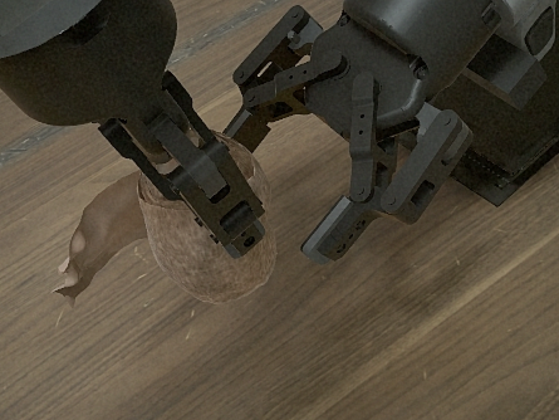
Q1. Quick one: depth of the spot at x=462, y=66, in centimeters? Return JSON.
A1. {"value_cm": 41.4}

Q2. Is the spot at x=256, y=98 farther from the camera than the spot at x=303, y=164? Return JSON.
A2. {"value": false}

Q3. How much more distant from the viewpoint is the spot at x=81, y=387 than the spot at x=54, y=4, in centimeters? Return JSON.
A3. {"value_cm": 27.0}

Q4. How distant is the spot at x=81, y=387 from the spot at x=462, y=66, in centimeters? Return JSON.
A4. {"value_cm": 31.7}

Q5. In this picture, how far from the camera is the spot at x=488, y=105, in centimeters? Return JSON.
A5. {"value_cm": 58.9}

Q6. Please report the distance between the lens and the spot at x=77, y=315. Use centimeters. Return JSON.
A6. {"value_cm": 55.4}

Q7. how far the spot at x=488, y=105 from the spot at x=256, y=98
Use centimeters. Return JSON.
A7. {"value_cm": 21.9}

